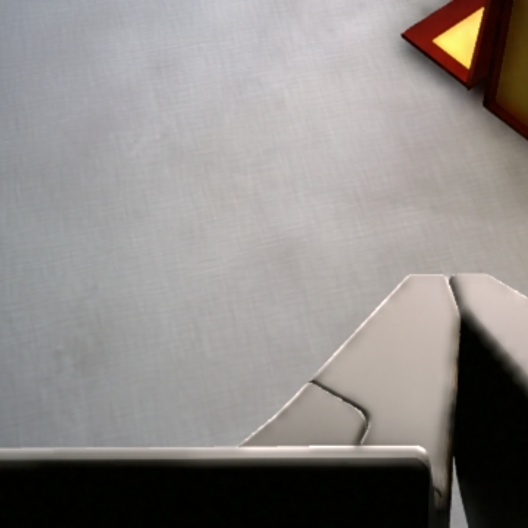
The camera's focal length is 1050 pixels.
How far is point x=140, y=49 in front of your fingers, counting only the direction they point?
317mm
left/right distance from the fingertips to point x=140, y=49
Left: 93mm
What's the forward offset of point x=380, y=87 from the fingertips along the tool axis?
301mm
